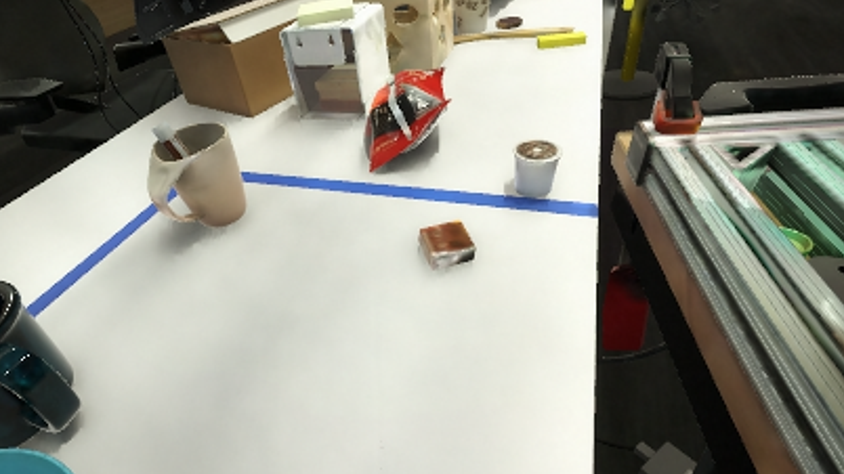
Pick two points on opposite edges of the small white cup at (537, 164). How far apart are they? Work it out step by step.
Physical size ≈ 6.1 cm
Edges: (537, 138), (537, 197)
Size in the image = 197 - 138 = 59 px
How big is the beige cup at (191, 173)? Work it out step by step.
Physical size ≈ 11.0 cm
Edges: (180, 128), (204, 224)
Size in the image = sqrt((204 - 180)^2 + (224 - 128)^2) = 99 px
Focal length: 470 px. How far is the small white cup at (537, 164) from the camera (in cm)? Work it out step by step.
Depth = focal length * physical size / size in the image = 470 * 6.1 / 59 = 48.6 cm
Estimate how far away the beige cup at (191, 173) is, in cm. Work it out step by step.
Depth = focal length * physical size / size in the image = 470 * 11.0 / 99 = 52.2 cm
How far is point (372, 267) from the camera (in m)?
0.444
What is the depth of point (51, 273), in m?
0.515
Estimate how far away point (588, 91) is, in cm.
67.3
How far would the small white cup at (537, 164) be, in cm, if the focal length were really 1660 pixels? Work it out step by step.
Depth = focal length * physical size / size in the image = 1660 * 6.1 / 59 = 171.6 cm
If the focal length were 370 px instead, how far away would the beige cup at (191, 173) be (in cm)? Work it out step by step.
Depth = focal length * physical size / size in the image = 370 * 11.0 / 99 = 41.1 cm
